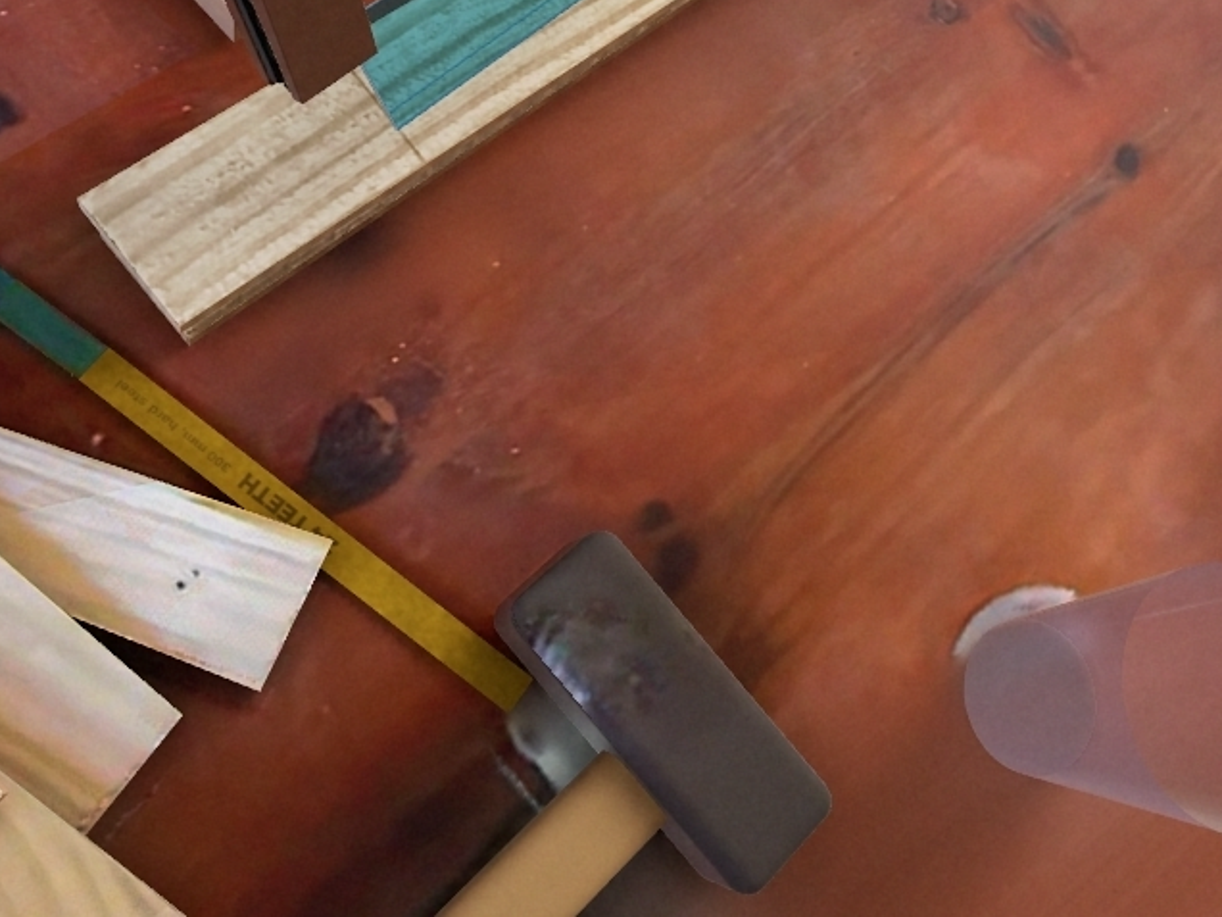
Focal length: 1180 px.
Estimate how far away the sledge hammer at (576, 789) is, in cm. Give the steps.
Actual span ≈ 9.4 cm
Opposite edges: (465, 884), (725, 665)
Span in pixels = sqrt((725 - 465)^2 + (884 - 665)^2) = 340 px
Distance from the camera = focal length * actual span / span in pixels = 1180 * 9.4 / 340 = 32.6 cm
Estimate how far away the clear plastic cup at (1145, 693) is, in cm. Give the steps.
Actual span ≈ 6.3 cm
Opposite edges: (1145, 578), (1145, 811)
Span in pixels = 811 - 578 = 233 px
Distance from the camera = focal length * actual span / span in pixels = 1180 * 6.3 / 233 = 31.9 cm
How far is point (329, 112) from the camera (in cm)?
36.8
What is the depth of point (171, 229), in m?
0.345
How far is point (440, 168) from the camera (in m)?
0.389
